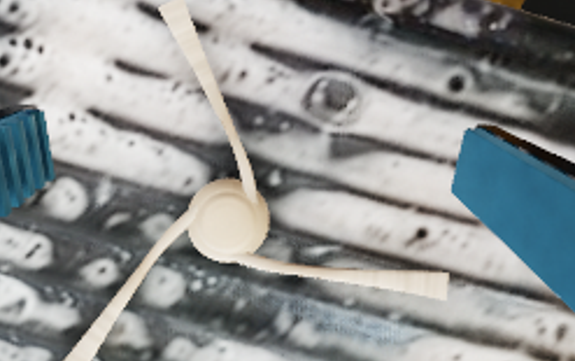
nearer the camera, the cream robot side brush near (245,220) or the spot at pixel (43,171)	the spot at pixel (43,171)
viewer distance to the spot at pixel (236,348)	14.7 cm
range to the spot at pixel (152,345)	14.2 cm
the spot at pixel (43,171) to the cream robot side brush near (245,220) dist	6.6 cm
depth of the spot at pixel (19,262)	13.4 cm
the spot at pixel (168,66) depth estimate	13.8 cm
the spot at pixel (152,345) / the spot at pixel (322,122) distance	10.4 cm
